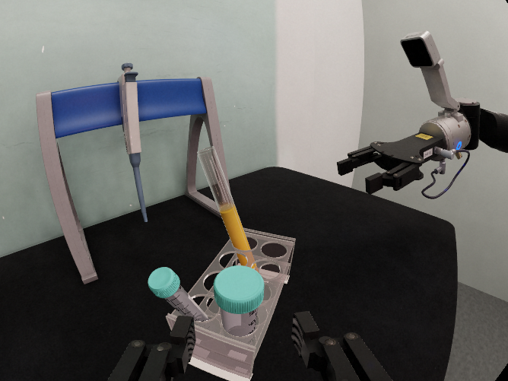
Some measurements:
pre-approach TCP alignment for the test tube seen at (209,157):
3.0cm to the left, 10.1cm up
L/R of point (174,249) w.r.t. gripper:
Left
point (392,233) sideways correction:
31.0cm to the right
wrist-cam TCP alignment to point (214,119):
4.3cm to the left, 20.1cm up
